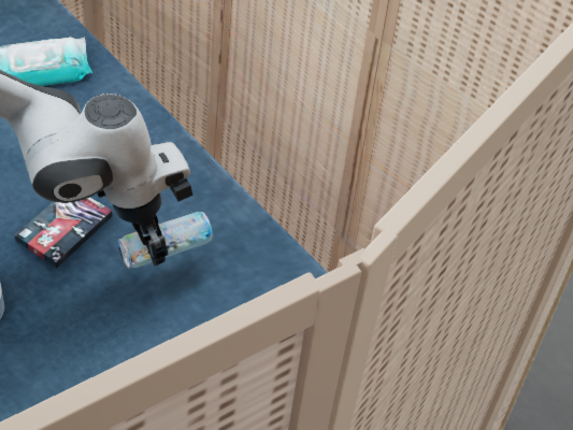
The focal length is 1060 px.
The range from the camera to the spot at (412, 147) is 2.17 m.
The 3D distance between the spot at (97, 391) and the spot at (412, 147) comes to 1.67 m.
The spot at (97, 391) appears at a camera distance of 0.55 m.
In the depth comparison of the spot at (532, 282) and the spot at (389, 26), the closer one is the spot at (532, 282).
